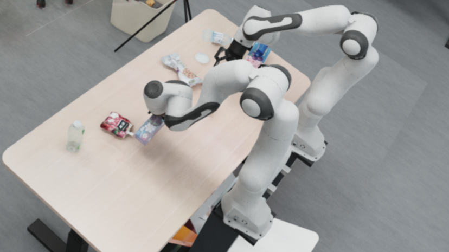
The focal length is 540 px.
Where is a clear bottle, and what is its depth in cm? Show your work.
Location: (224, 39)
Endpoints: (202, 34), (231, 40)
Apparent span = √((231 − 202)² + (40 − 34)²) = 30 px
True span ≈ 15.2 cm
Distance from the camera = focal length × true span ÷ apparent span = 540 × 15.2 ÷ 30 = 273.6 cm
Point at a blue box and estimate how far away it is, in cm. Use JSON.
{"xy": [147, 127], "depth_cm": 219.3}
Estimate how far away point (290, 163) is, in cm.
251.0
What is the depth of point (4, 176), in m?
2.74
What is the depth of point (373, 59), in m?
2.03
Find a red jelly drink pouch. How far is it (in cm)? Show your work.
Location: (114, 123)
Endpoints: (106, 118), (129, 131)
Apparent span = √((129 − 106)² + (131 − 118)²) = 26 px
True span ≈ 10.7 cm
Distance from the camera = focal length × true span ÷ apparent span = 540 × 10.7 ÷ 26 = 222.2 cm
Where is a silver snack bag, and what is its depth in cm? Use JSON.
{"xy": [170, 60], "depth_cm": 256.7}
